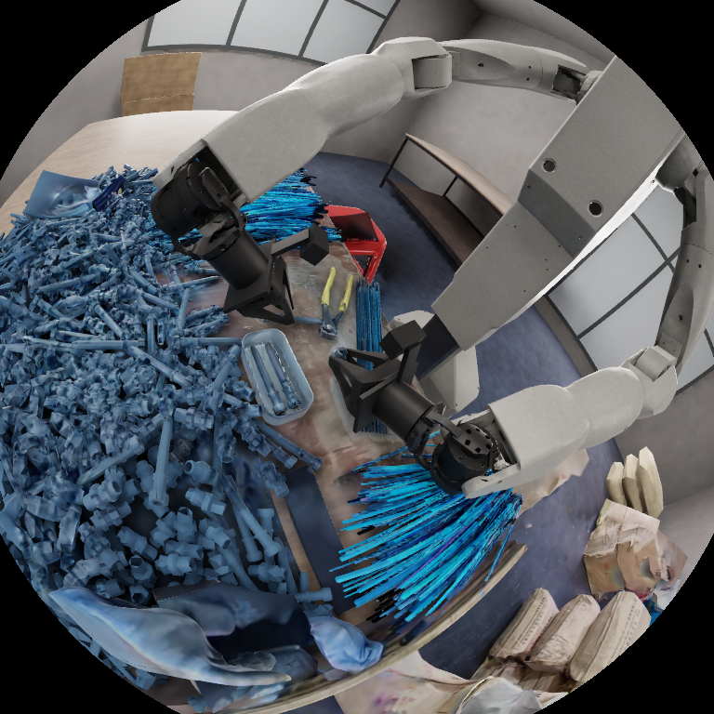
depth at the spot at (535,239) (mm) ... 466
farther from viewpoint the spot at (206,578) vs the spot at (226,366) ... spot at (226,366)
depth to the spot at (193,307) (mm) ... 363
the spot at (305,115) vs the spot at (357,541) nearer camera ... spot at (305,115)
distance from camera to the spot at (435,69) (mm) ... 240
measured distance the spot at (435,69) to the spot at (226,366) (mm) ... 526
